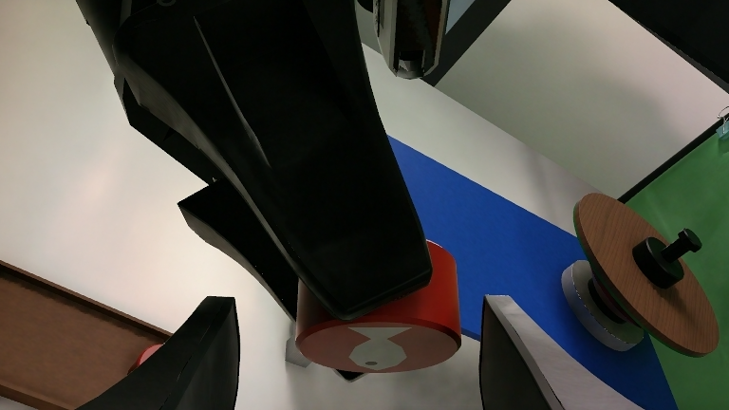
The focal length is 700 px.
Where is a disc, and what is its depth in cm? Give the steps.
Pixel: (681, 329)
Edge pixels: (580, 199), (711, 352)
Apparent span = √((711 - 580)² + (352 - 199)²) = 201 px
Real span ≈ 15.3 cm
Depth = focal length · real span / apparent span = 700 · 15.3 / 201 = 53.3 cm
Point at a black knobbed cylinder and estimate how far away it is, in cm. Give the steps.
Pixel: (657, 253)
Edge pixels: (643, 273), (696, 235)
Apparent span = √((696 - 643)² + (273 - 235)²) = 65 px
Real span ≈ 5.0 cm
Depth = focal length · real span / apparent span = 700 · 5.0 / 65 = 53.8 cm
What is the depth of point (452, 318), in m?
0.14
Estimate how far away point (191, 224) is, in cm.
20.3
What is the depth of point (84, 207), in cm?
50.1
